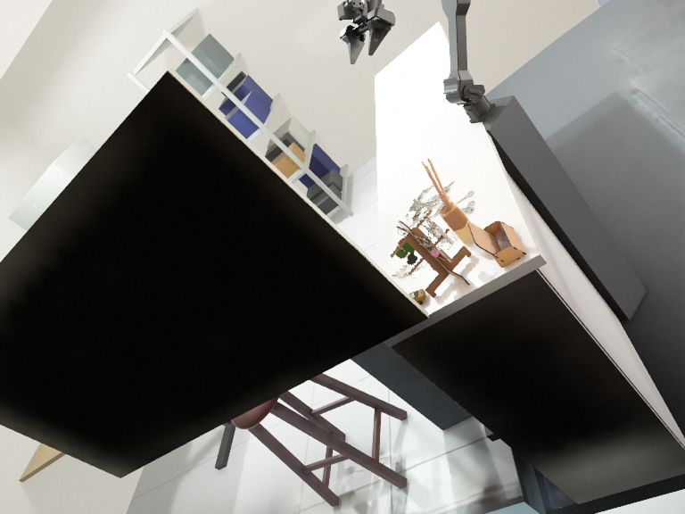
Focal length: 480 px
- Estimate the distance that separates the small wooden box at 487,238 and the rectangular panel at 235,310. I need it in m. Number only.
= 0.565
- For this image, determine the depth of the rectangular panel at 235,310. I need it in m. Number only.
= 1.053
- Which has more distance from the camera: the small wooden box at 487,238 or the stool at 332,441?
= stool
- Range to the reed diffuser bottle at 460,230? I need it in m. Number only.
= 1.107
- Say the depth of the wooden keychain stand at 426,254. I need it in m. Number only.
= 1.054
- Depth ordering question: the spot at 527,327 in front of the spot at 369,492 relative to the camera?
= Yes
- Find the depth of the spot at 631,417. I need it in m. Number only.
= 1.273
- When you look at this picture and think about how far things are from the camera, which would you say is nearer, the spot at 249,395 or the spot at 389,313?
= spot at 389,313
